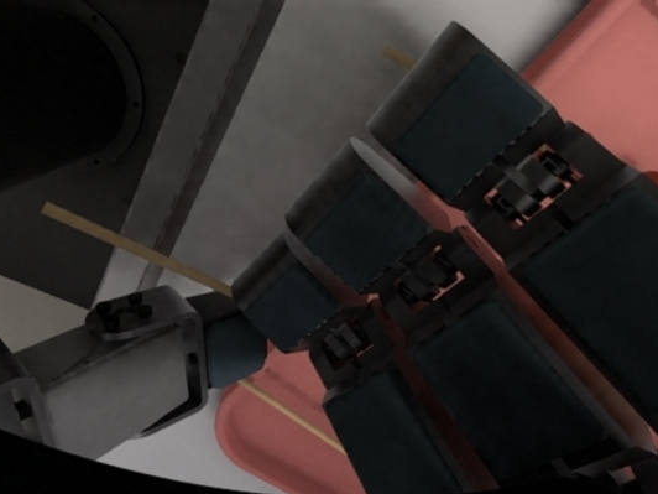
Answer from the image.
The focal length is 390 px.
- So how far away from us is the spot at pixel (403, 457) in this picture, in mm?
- 90 mm
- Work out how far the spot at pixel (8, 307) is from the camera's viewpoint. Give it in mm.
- 968 mm
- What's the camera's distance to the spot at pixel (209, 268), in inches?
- 6.2 in
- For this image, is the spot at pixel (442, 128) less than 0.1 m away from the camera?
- yes
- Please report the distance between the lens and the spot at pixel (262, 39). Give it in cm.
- 14.6 cm
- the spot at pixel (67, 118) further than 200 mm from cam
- yes
